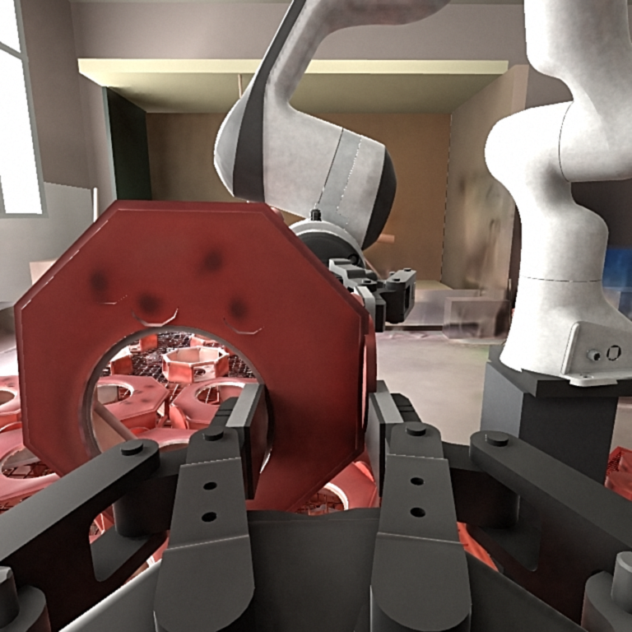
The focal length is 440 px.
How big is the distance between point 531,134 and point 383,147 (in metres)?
0.320

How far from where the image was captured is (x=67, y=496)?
0.285 ft

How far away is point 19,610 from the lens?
2.75 inches

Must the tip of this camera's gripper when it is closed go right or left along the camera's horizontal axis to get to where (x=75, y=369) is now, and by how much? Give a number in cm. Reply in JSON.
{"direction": "left", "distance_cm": 8.0}

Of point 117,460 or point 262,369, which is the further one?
point 262,369

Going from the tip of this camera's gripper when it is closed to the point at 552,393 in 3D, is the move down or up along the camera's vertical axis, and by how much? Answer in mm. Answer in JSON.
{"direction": "down", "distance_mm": 76}

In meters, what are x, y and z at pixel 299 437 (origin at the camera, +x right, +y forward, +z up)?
(-0.006, 0.147, -0.041)

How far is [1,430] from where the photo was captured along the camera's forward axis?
42.2 cm

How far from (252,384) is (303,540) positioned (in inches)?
3.07

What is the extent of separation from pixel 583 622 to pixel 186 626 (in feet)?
0.210

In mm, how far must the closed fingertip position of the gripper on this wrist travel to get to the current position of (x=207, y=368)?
752

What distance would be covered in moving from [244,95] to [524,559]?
0.424 meters

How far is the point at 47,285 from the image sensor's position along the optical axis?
0.141 m

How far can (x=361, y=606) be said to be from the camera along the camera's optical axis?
0.060 meters

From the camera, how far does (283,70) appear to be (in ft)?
1.345

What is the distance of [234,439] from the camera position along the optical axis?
0.109 m

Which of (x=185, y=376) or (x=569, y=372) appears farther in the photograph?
(x=185, y=376)

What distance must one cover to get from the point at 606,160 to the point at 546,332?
23.8 centimetres

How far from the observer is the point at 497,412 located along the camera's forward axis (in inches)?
28.56

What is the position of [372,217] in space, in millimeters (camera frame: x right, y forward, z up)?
(55, 429, 96)

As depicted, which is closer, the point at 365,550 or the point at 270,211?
the point at 365,550

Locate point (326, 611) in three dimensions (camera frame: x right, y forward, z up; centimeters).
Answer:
(0.1, 6.1, -4.1)

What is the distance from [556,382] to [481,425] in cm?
20.8

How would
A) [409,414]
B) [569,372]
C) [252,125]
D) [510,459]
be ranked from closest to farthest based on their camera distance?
[510,459] → [409,414] → [252,125] → [569,372]

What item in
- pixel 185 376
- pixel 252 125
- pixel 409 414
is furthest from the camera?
pixel 185 376

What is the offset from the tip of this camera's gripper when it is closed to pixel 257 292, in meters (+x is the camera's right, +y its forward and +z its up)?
(-0.019, -0.009, 0.041)

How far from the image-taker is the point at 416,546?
61 mm
